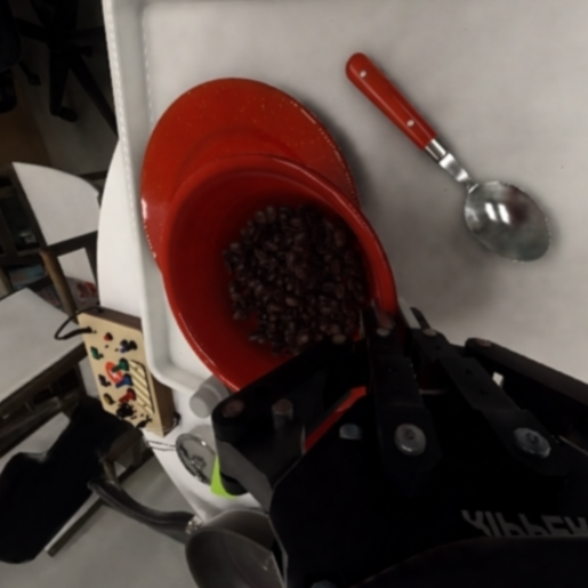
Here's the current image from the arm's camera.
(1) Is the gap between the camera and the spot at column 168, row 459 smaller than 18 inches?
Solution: no
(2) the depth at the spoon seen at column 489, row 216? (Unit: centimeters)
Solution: 20.2 centimeters
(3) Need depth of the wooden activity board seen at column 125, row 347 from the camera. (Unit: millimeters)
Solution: 442 millimeters
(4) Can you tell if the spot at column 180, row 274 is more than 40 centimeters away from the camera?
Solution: no
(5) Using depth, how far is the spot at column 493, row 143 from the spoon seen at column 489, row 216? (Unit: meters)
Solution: 0.050 meters
